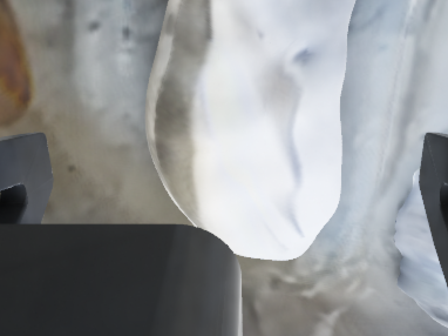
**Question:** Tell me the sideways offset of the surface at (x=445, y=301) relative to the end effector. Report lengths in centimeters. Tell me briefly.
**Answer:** Taken left-right from the claw, the surface at (x=445, y=301) is located 6.6 cm to the right.

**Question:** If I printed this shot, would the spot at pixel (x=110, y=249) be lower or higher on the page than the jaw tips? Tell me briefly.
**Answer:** In the shot, the spot at pixel (x=110, y=249) appears lower than the jaw tips.

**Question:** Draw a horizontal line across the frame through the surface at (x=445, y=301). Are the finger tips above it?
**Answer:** Yes.

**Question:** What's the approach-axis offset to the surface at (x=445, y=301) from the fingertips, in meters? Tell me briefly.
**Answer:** The axial distance from the jaws to the surface at (x=445, y=301) is 0.023 m.

